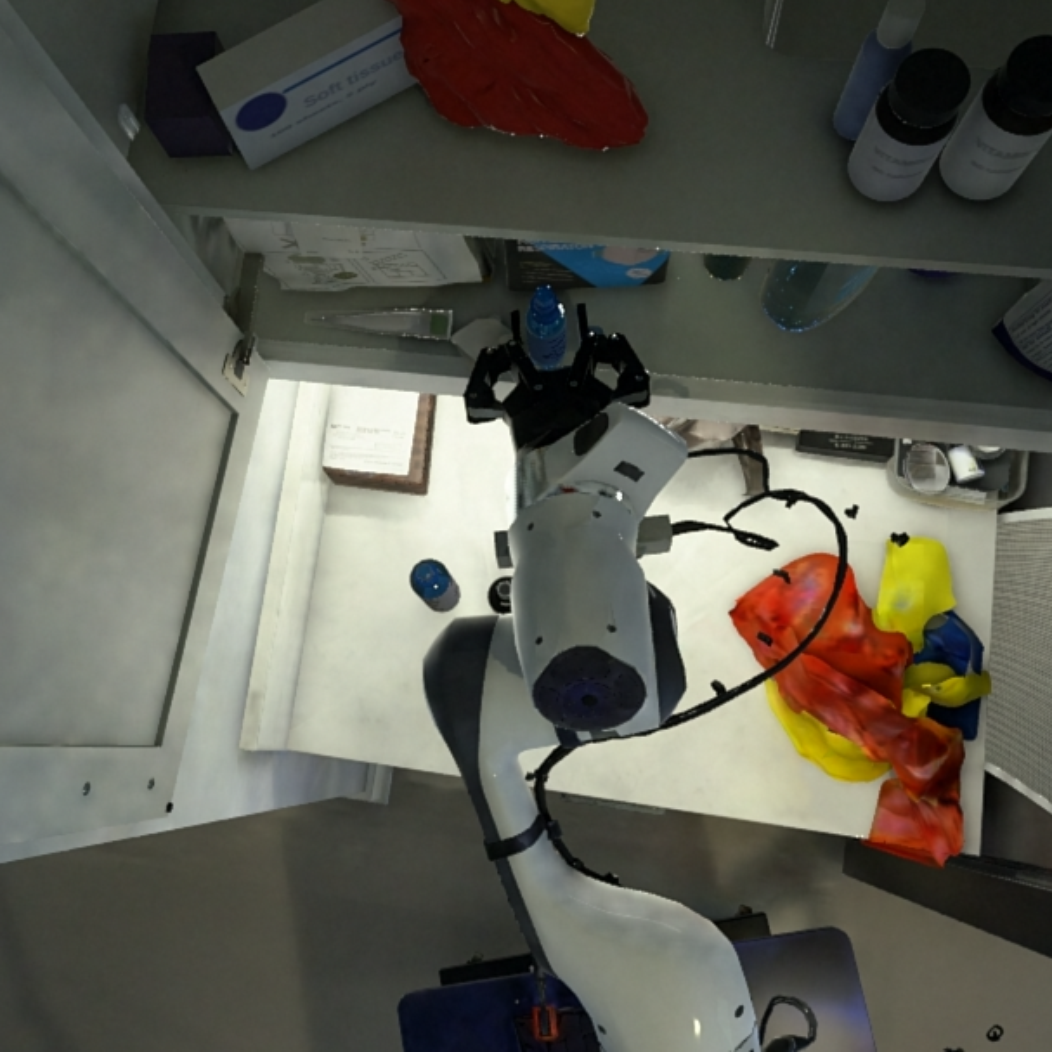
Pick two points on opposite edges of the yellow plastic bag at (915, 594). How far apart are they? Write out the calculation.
Actual span: about 8.8 cm
Opposite edges: (880, 587), (954, 602)
Apparent span = sqrt((954 - 880)^2 + (602 - 587)^2) = 76 px
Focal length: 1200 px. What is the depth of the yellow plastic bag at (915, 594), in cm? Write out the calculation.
Distance from the camera = focal length * actual span / apparent span = 1200 * 8.8 / 76 = 138.9 cm
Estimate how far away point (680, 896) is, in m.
2.28
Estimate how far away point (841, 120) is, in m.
0.73
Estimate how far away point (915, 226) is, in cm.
73.4
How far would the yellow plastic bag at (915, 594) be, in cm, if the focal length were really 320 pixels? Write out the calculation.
Distance from the camera = focal length * actual span / apparent span = 320 * 8.8 / 76 = 37.1 cm
